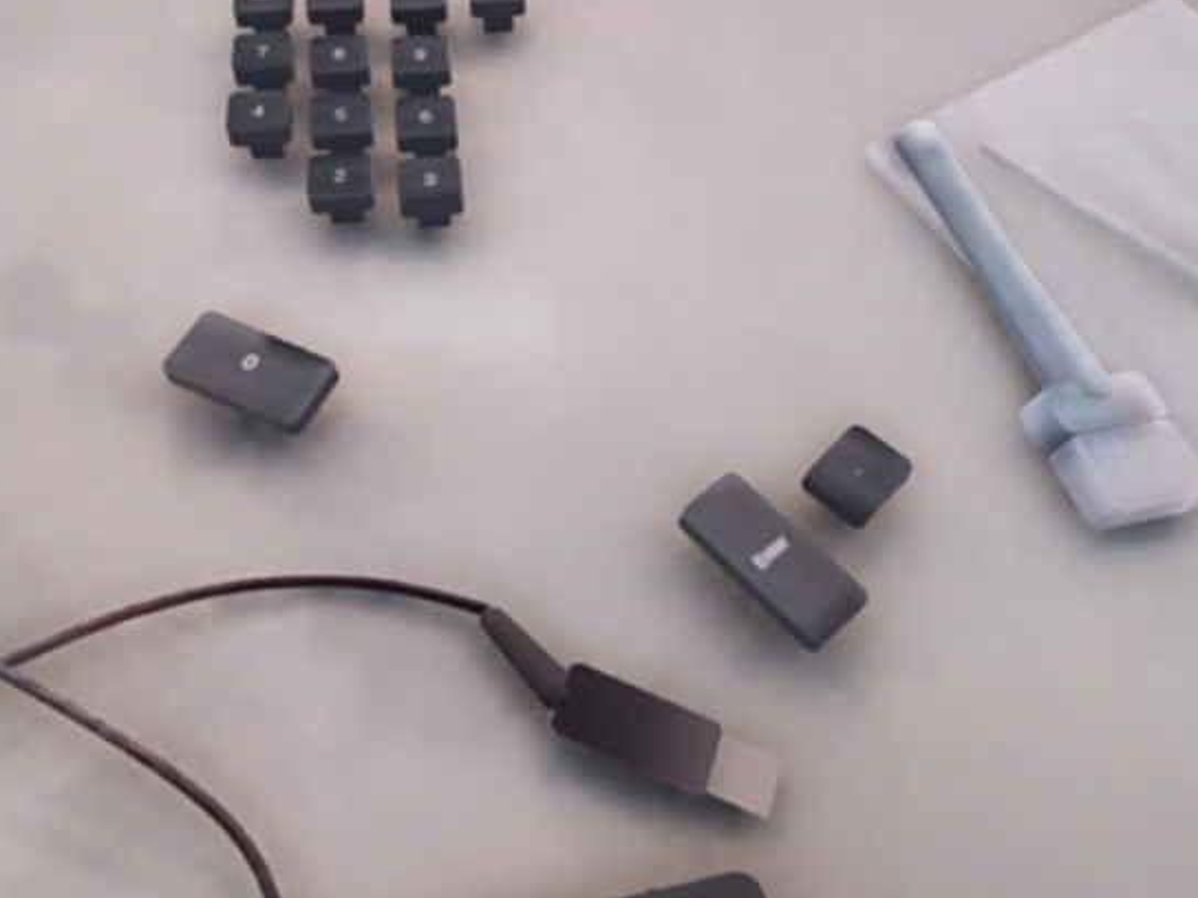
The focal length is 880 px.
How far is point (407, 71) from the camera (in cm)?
23.2
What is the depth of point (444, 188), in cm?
21.4
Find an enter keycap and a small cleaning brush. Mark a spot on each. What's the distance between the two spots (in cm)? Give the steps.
Enter keycap: pixel (766, 559), depth ~ 17.1 cm
Small cleaning brush: pixel (1130, 479), depth ~ 18.2 cm
Gap across the image ~ 8.0 cm
Depth gap = 18.2 - 17.1 = 1.1 cm
Distance = sqrt(gap across the image**2 + depth gap**2) = sqrt(8.0**2 + 1.1**2) = 8.1 cm
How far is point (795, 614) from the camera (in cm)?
16.5
